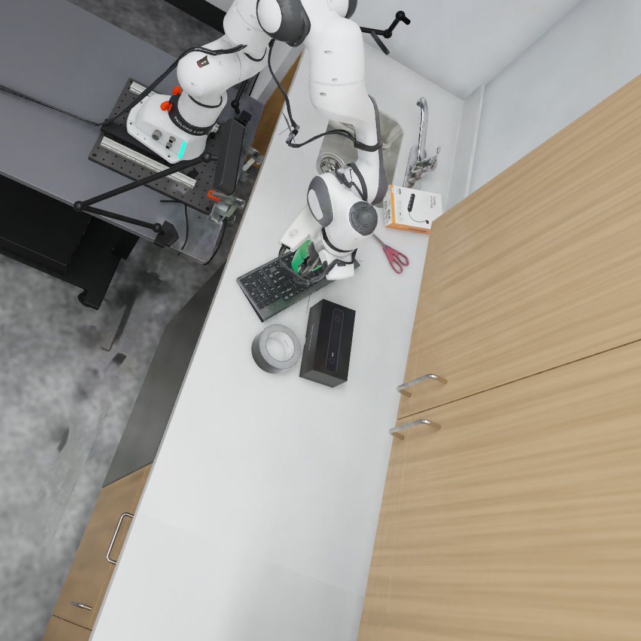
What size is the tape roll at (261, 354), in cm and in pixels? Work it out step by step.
Real size ≈ 12.6 cm
Opposite edges: (255, 362), (296, 335)
Size in pixels = √((296 - 255)² + (362 - 335)²) = 49 px
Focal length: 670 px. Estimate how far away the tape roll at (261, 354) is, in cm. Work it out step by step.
Depth = focal length × real size / size in pixels = 670 × 12.6 / 49 = 172.3 cm
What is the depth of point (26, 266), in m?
2.441
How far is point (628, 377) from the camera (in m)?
0.778
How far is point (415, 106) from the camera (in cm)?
232.6
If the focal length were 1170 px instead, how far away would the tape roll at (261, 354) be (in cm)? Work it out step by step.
Depth = focal length × real size / size in pixels = 1170 × 12.6 / 49 = 300.9 cm
